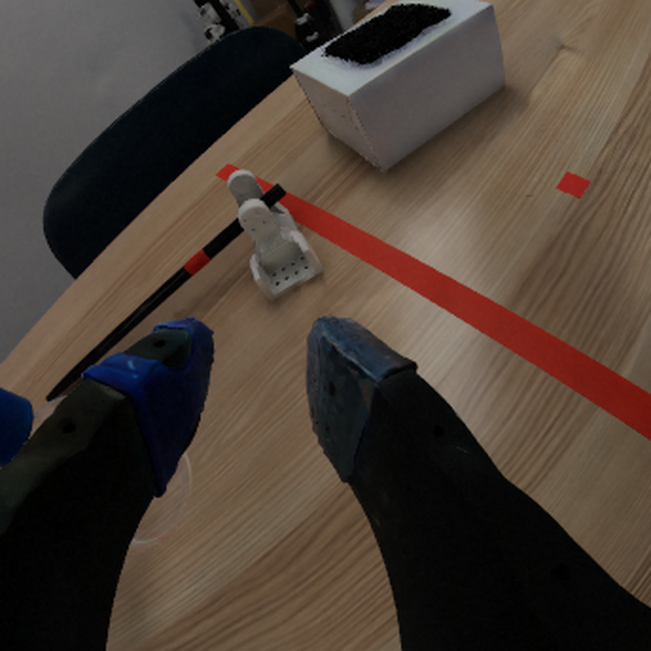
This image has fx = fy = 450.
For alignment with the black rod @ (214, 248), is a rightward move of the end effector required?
No
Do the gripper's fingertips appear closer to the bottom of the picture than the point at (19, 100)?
Yes.
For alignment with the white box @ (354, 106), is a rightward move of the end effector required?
Yes
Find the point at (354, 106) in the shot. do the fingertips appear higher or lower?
The fingertips are lower in the shot.
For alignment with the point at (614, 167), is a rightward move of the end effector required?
Yes
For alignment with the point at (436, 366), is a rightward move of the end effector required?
Yes
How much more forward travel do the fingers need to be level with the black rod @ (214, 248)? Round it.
Close to 22 cm.
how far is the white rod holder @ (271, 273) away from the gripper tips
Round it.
Estimated at 24 cm.
